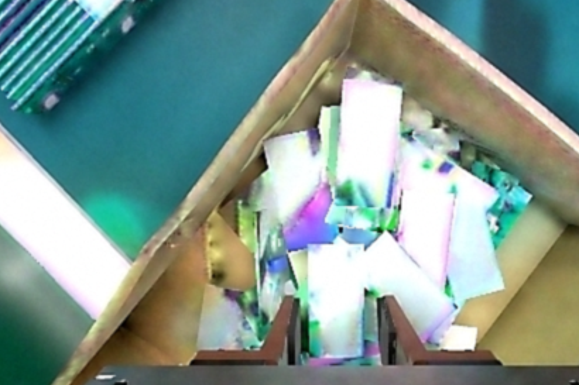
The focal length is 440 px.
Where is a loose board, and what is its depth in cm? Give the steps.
Position in the image: (345, 295)
Endpoints: (336, 244), (336, 358)
Span in the image = 358 − 244 = 114 px
True span ≈ 5.7 cm
Distance = focal length × true span ÷ span in the image = 440 × 5.7 ÷ 114 = 22.0 cm
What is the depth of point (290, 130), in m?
0.242
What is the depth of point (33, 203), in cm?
24.8
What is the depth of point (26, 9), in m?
0.217
